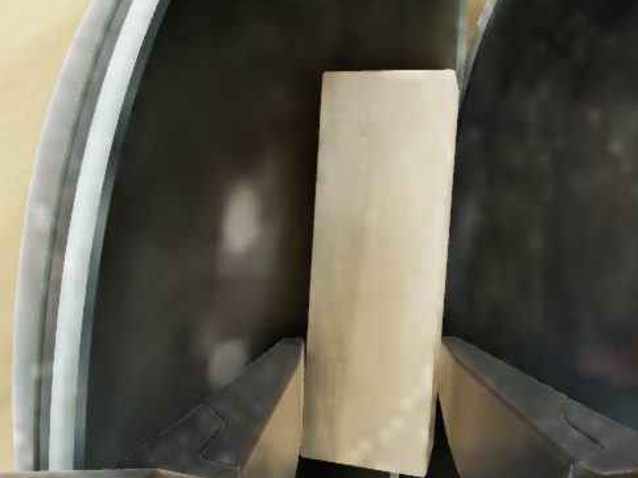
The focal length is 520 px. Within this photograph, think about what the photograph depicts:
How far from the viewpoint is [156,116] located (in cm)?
8.5

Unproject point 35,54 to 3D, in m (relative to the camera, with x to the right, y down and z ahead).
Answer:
(-0.056, -0.037, 0.108)

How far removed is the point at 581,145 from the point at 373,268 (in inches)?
2.28

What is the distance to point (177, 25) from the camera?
0.08 metres

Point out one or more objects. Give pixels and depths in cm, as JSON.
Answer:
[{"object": "wooden block", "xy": [366, 230], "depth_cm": 9.6}]

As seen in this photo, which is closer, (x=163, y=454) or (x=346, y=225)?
(x=163, y=454)

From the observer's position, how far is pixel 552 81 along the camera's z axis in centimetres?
11.5

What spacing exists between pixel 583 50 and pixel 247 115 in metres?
0.08

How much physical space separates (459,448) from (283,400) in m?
0.04

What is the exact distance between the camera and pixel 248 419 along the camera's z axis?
0.07 metres

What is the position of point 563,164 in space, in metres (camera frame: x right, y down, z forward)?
(0.056, -0.017, 0.114)

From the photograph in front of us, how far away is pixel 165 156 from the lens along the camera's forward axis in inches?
3.47

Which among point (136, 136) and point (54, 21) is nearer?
point (136, 136)

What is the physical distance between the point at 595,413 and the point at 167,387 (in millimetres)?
70

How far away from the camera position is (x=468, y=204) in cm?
11.2

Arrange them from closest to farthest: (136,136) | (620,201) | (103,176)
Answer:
(103,176), (136,136), (620,201)

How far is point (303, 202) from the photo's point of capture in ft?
0.37

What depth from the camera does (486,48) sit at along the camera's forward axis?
0.11 meters
